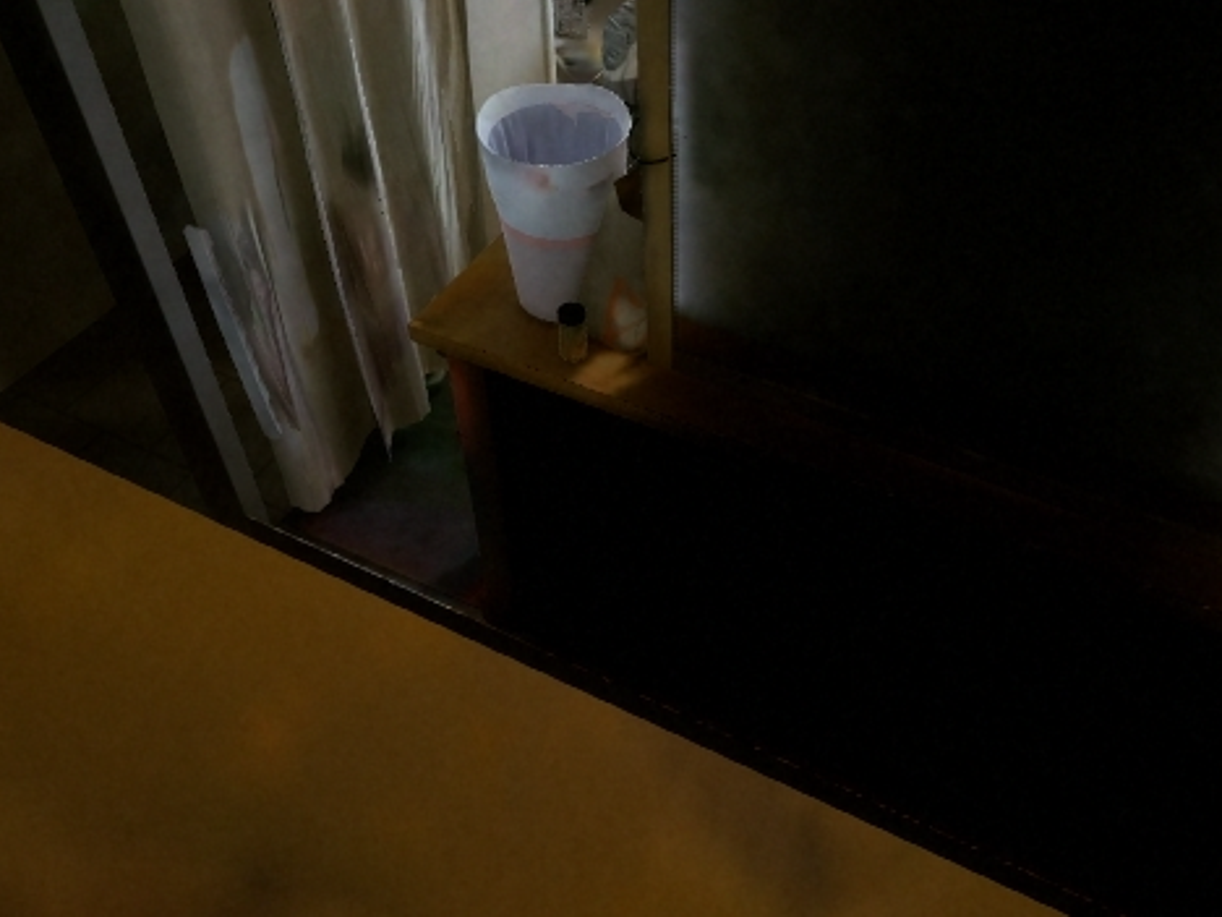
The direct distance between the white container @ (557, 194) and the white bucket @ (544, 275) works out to 0.17m.
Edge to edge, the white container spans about 0.21m.
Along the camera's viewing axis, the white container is 1.59m out.
